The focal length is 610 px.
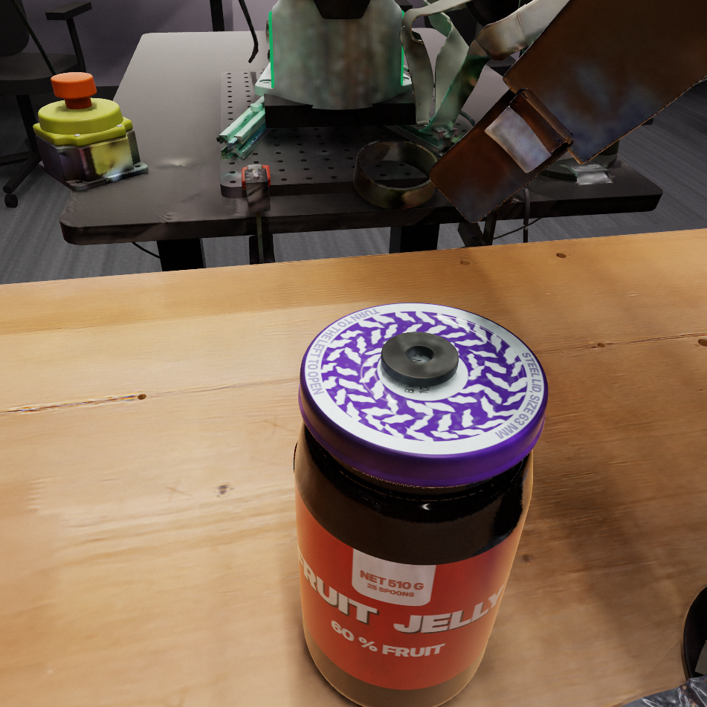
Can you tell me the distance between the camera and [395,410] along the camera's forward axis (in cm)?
15.0

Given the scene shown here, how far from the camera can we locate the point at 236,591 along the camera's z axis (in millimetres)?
251

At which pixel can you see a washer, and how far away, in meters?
[441,364], 0.156 meters

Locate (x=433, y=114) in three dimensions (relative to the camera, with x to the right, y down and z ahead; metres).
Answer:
(0.103, -0.311, 0.795)

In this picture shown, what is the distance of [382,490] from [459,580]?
36 mm

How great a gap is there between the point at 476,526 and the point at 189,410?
0.727 ft

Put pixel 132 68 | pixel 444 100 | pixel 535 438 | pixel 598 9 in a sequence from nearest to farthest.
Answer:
1. pixel 598 9
2. pixel 535 438
3. pixel 444 100
4. pixel 132 68

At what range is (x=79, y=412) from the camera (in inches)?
13.14

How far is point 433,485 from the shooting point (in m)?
0.139

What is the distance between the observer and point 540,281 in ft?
1.500

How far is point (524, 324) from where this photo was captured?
0.412 m

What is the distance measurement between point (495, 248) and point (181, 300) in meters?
0.251

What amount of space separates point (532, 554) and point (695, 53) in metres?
0.216

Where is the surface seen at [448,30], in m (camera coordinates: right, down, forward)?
(0.108, -0.367, 0.696)

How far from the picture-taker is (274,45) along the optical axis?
2.160 ft

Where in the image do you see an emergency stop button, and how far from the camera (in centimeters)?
[74,137], 58.7 centimeters

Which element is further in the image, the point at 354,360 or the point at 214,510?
the point at 214,510

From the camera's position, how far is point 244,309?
418mm

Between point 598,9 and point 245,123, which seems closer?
point 598,9

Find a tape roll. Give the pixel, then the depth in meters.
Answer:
[365, 186], 0.587 meters
